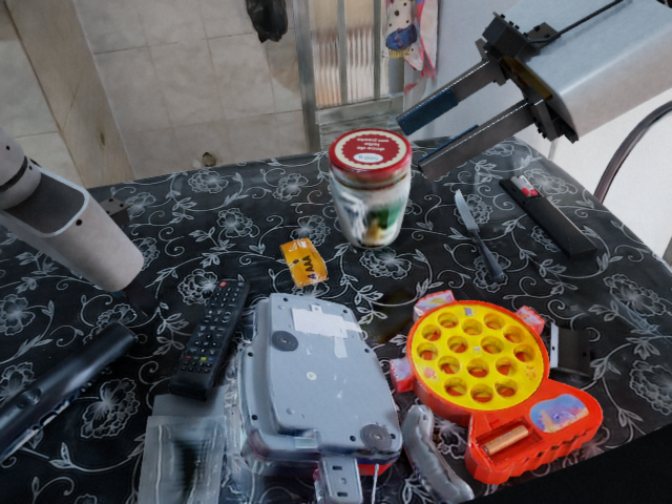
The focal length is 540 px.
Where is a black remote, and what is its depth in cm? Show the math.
Location: (212, 334)
Edges: (193, 330), (229, 346)
Size in pixels = sqrt((229 - 193)^2 + (346 - 330)^2) = 39 px
True size ≈ 4.5 cm
Distance from the camera = focal length * true size / size in pixels = 540 * 4.5 / 39 = 62.3 cm
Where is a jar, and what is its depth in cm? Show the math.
Location: (377, 216)
Edges: (336, 209), (405, 207)
Size in pixels = sqrt((405 - 336)^2 + (209 - 207)^2) = 69 px
True size ≈ 8.8 cm
Distance from the camera = focal length * true size / size in pixels = 540 * 8.8 / 69 = 68.9 cm
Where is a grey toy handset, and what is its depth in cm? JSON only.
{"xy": [439, 478], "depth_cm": 46.2}
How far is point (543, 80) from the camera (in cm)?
38.8
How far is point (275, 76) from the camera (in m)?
1.923
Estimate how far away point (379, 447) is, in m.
0.466
